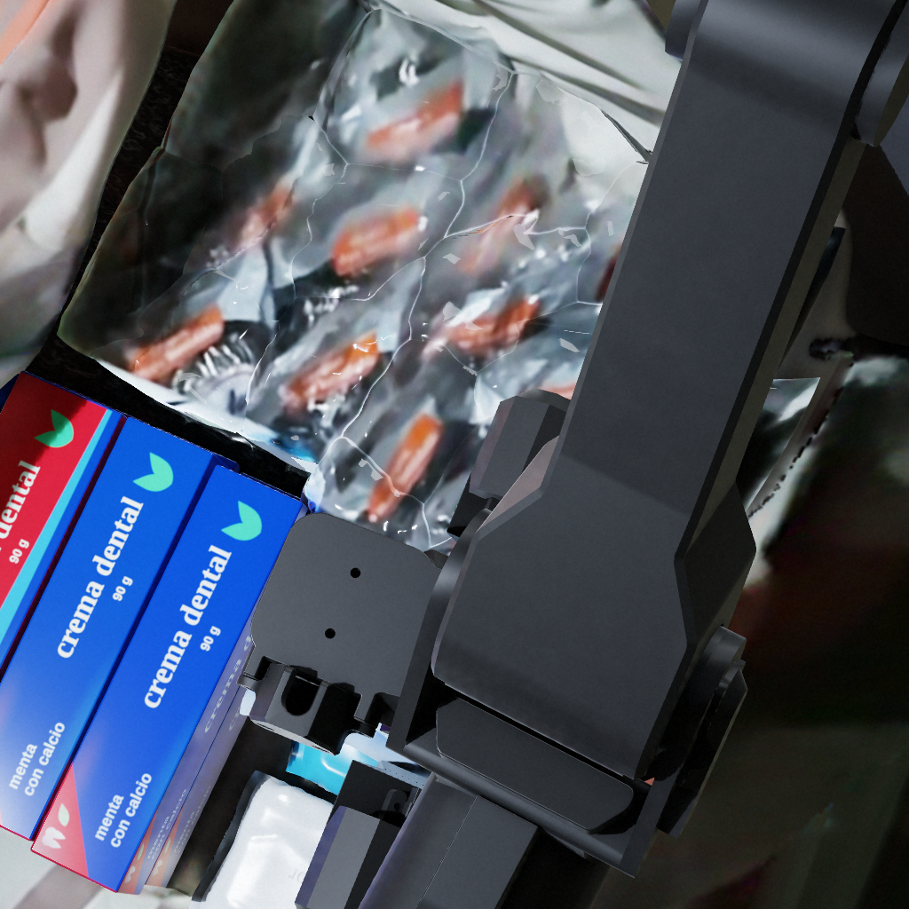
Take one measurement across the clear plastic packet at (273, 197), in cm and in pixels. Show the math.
Real size ≈ 7.0 cm
Endpoints: (237, 288), (307, 115)
Apparent size = √((307 - 237)² + (288 - 115)²) = 187 px
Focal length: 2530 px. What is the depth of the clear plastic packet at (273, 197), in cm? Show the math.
Distance = focal length · real size / apparent size = 2530 · 7.0 / 187 = 94.7 cm
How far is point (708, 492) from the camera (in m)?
0.59
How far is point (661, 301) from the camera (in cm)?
56.6
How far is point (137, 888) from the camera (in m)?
0.90
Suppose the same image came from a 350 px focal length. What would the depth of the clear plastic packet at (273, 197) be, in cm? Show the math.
Distance = focal length · real size / apparent size = 350 · 7.0 / 187 = 13.1 cm
